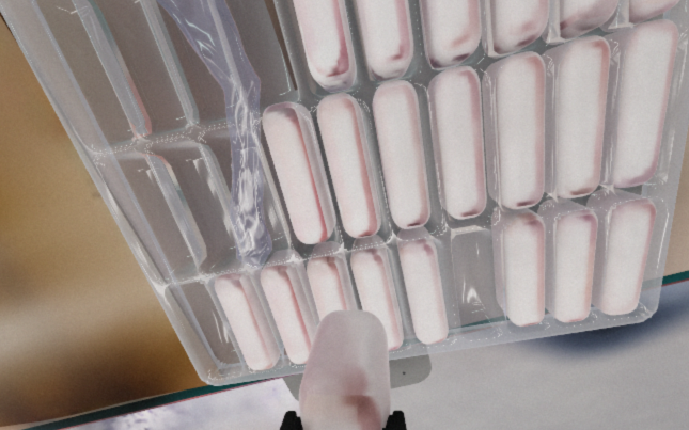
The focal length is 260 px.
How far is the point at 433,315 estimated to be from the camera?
21.5cm

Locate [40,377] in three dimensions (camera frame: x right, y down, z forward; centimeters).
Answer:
(-33.9, 18.4, 33.6)

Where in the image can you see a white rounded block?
(349, 421)

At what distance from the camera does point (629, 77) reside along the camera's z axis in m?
0.146

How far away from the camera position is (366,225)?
7.68 inches

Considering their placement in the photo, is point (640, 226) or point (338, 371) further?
point (640, 226)

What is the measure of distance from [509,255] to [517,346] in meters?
1.434

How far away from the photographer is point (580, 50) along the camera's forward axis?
0.144 m

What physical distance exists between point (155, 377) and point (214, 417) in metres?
1.670

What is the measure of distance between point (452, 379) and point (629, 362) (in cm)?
92.0

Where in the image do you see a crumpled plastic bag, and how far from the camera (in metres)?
[185, 3], 0.163 metres

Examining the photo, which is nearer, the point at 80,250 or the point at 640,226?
the point at 640,226

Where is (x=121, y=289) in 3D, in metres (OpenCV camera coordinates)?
(-0.217, 0.074, 0.285)

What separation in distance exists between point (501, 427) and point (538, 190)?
6.348 ft

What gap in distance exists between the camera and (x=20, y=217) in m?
0.268

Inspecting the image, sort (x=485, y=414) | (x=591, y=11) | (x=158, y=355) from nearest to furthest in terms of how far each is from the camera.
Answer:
(x=591, y=11)
(x=158, y=355)
(x=485, y=414)

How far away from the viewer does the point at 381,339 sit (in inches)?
3.83

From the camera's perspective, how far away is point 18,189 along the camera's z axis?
259mm

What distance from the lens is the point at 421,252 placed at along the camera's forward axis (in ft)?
0.649
